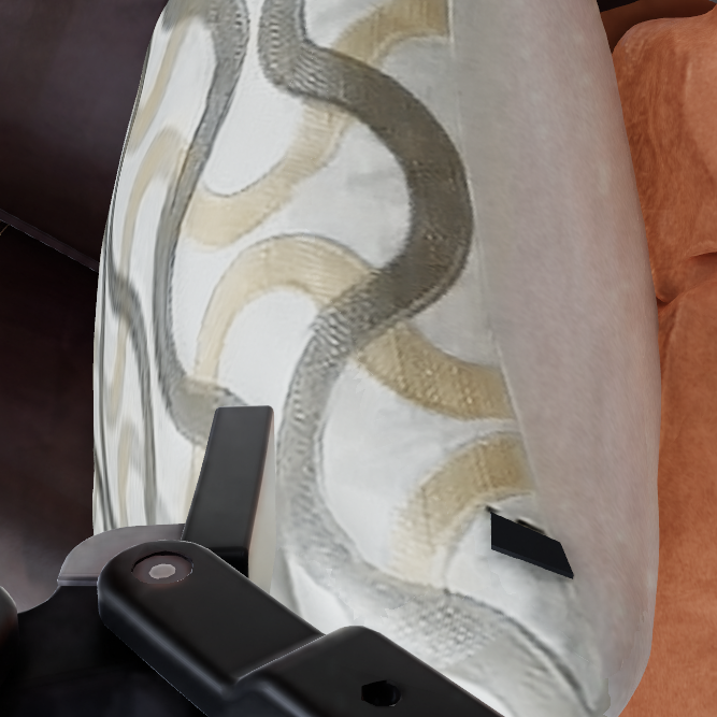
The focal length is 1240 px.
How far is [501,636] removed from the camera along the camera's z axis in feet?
1.023

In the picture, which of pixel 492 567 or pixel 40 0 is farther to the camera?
pixel 40 0

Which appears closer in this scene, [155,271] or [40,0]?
[155,271]

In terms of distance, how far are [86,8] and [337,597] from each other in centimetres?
51.4

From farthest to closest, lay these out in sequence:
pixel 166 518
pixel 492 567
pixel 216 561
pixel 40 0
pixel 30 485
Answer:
pixel 40 0 → pixel 30 485 → pixel 166 518 → pixel 492 567 → pixel 216 561

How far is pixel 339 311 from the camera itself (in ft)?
1.258

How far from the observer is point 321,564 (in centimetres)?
35.8

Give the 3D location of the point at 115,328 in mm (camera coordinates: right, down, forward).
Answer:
(-106, -13, 541)

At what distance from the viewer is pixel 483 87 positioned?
1.440 feet

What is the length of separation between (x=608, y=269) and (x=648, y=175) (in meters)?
0.138

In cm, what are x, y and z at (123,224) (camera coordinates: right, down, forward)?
(-10.2, -5.8, 53.7)

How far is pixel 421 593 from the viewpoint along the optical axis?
1.078ft

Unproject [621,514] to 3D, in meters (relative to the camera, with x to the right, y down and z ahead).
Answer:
(0.076, 0.045, 0.358)

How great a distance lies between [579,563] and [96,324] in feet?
1.208

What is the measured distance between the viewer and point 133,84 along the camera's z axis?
0.767 m

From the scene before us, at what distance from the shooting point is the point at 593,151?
0.462 m

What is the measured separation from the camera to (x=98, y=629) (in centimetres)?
11.5

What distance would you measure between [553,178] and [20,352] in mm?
434

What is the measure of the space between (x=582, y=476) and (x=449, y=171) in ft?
0.392

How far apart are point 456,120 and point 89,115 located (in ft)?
1.371

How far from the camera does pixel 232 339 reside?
0.412m

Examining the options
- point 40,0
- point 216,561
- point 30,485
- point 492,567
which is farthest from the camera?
point 40,0

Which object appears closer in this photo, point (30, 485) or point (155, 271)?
point (155, 271)
